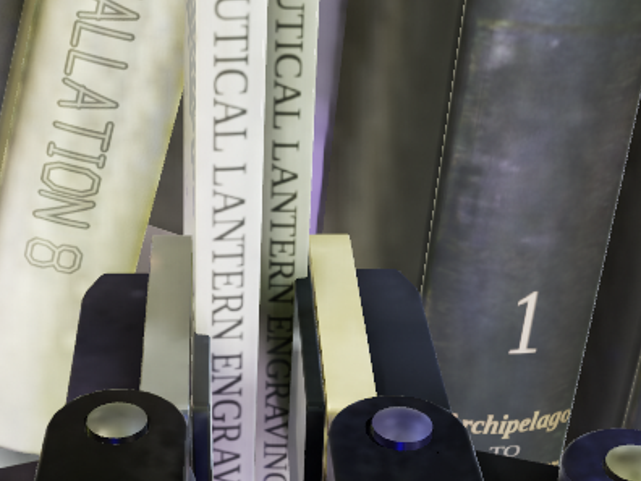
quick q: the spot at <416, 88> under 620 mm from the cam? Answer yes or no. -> Yes.
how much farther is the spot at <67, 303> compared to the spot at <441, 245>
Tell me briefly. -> 72 mm more distance.
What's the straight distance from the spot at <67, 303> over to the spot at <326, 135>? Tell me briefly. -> Somewhere around 192 mm.
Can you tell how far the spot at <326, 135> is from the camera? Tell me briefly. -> Its depth is about 534 mm.
